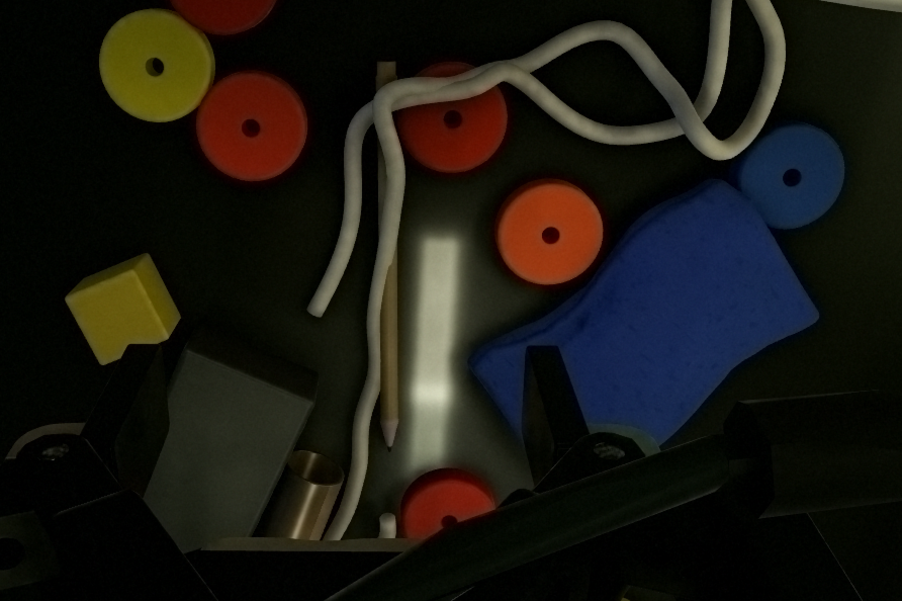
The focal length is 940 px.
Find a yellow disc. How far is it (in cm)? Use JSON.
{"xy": [132, 88], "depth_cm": 31.2}
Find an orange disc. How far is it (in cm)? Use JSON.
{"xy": [558, 260], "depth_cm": 33.0}
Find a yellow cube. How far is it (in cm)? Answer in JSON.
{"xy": [118, 291], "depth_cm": 32.0}
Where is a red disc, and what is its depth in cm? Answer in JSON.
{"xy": [203, 3], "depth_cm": 30.4}
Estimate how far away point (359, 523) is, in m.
0.37
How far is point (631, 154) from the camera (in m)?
0.33
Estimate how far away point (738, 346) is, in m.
0.33
